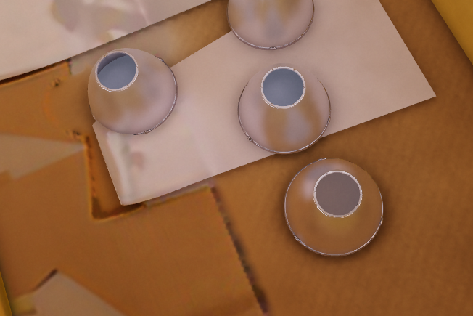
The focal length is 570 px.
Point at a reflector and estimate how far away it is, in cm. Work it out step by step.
Location: (273, 116)
Edge pixels: (251, 77), (316, 142)
Size in the image = sqrt((316 - 251)**2 + (142 - 77)**2) = 92 px
Actual size ~ 6.8 cm
Distance from the camera = focal length * actual size / size in the image = 570 * 6.8 / 92 = 42.1 cm
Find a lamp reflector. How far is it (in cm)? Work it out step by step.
Location: (301, 195)
Edge pixels: (283, 207), (383, 207)
Size in the image = 383 - 283 = 100 px
Actual size ~ 6.9 cm
Distance from the camera = focal length * actual size / size in the image = 570 * 6.9 / 100 = 39.3 cm
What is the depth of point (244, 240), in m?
0.413
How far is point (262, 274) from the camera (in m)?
0.405
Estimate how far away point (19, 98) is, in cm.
45.9
